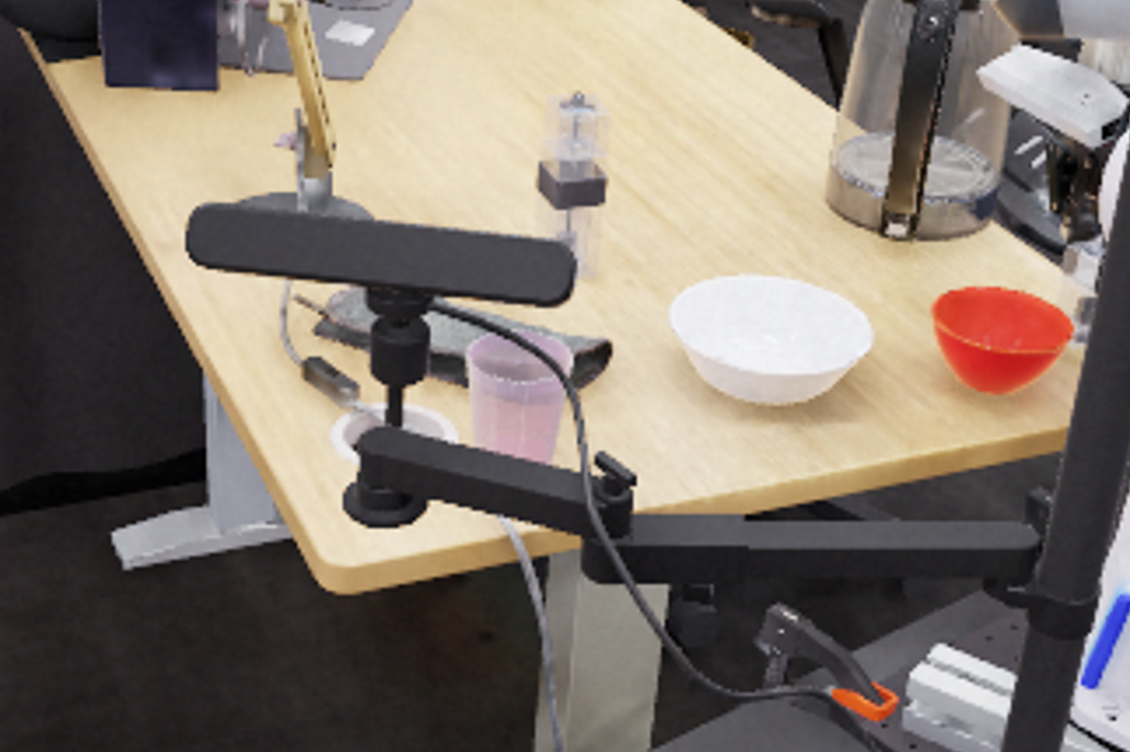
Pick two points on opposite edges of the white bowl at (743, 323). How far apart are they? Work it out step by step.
Actual span ≈ 15.3 cm
Opposite edges: (678, 341), (871, 341)
Span in pixels = 871 − 678 = 193 px
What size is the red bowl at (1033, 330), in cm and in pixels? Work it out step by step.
Actual span ≈ 11.0 cm
Opposite edges: (934, 341), (1069, 341)
Span in pixels = 1069 − 934 = 135 px
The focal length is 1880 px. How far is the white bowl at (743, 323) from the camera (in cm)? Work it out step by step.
Depth = focal length × actual span / span in pixels = 1880 × 15.3 / 193 = 149.0 cm
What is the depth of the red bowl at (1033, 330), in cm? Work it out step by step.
Depth = focal length × actual span / span in pixels = 1880 × 11.0 / 135 = 153.2 cm
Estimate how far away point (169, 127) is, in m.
1.85
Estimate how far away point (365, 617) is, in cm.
248.0
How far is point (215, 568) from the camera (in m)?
2.56
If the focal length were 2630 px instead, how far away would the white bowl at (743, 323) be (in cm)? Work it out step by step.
Depth = focal length × actual span / span in pixels = 2630 × 15.3 / 193 = 208.5 cm
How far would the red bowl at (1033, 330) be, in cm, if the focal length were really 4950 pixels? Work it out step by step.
Depth = focal length × actual span / span in pixels = 4950 × 11.0 / 135 = 403.3 cm
